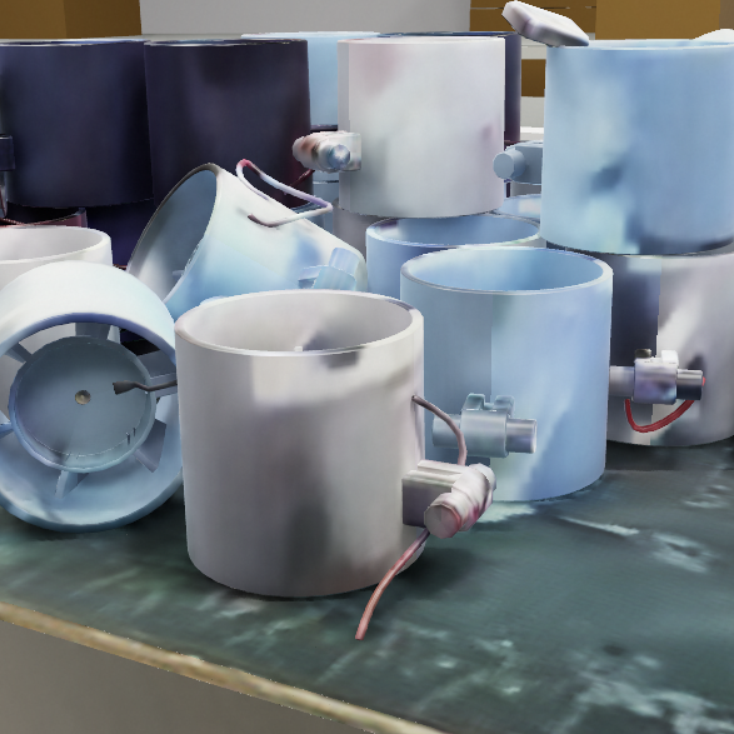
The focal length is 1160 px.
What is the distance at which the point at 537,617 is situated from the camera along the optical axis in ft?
0.794

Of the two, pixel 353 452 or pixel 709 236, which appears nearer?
pixel 353 452

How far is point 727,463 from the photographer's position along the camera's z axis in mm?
320

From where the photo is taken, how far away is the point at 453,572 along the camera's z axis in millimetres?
262

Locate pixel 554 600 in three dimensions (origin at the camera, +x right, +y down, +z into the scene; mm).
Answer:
(40, 50, 248)

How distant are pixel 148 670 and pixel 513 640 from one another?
73 millimetres

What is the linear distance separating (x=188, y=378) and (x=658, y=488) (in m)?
0.131

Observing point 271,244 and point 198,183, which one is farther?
point 198,183

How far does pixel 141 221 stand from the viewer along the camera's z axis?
434 millimetres

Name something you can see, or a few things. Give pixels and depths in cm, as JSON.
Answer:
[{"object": "light blue housing", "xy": [634, 130], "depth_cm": 30.8}, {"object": "white plastic housing", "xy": [303, 504], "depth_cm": 24.4}]

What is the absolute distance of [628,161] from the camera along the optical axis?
0.311 metres

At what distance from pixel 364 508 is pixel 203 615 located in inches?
1.62

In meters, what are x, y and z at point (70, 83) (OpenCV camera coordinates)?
(-0.101, -0.096, 0.394)

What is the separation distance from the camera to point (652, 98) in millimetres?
304

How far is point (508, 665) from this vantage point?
224 millimetres

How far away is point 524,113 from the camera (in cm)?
129.8

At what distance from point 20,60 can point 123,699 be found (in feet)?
0.796

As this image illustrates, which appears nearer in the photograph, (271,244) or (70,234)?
(271,244)
